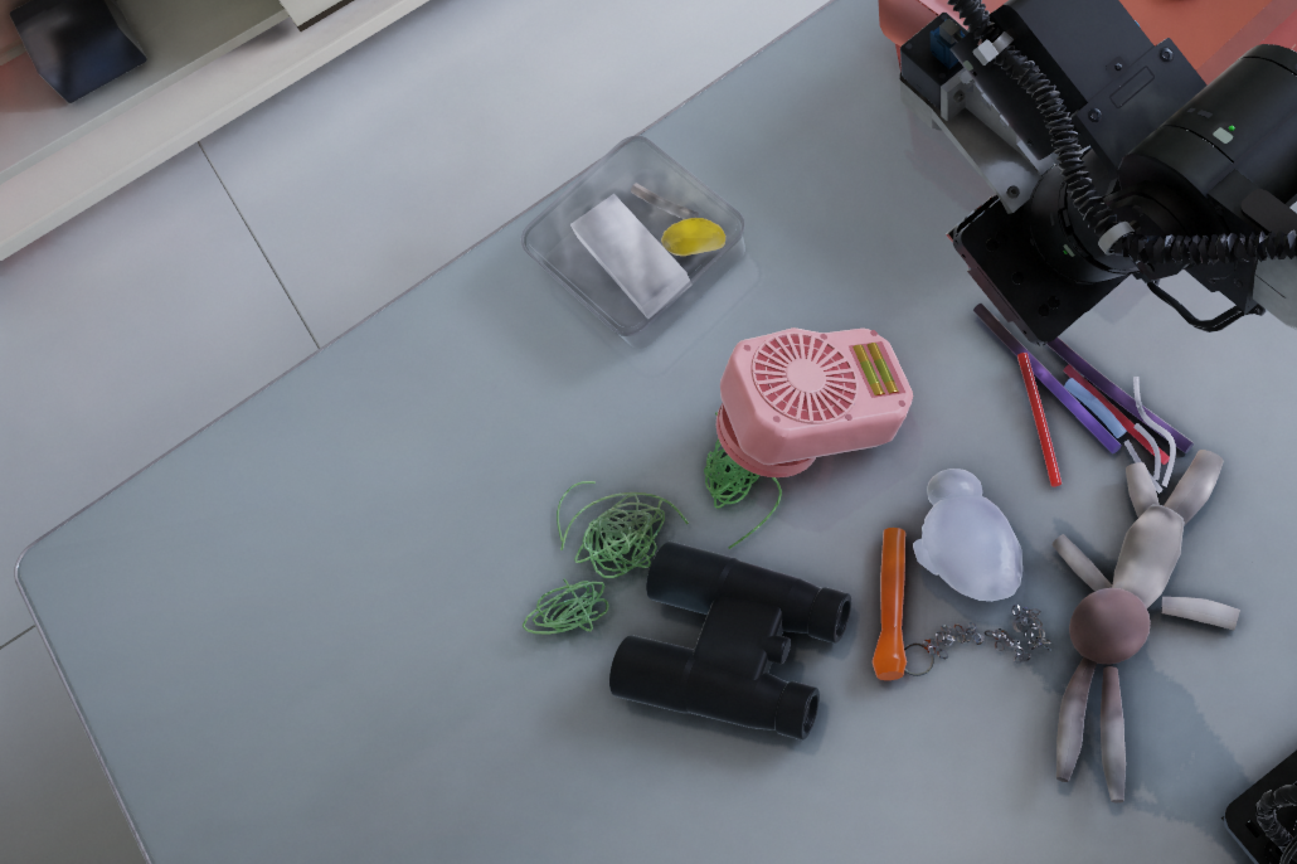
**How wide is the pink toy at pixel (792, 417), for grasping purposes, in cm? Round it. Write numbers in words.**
Eight centimetres.

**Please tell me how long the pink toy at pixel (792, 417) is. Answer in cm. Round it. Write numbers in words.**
Twelve centimetres.

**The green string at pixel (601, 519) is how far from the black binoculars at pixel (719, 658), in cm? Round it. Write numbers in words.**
Thirteen centimetres.

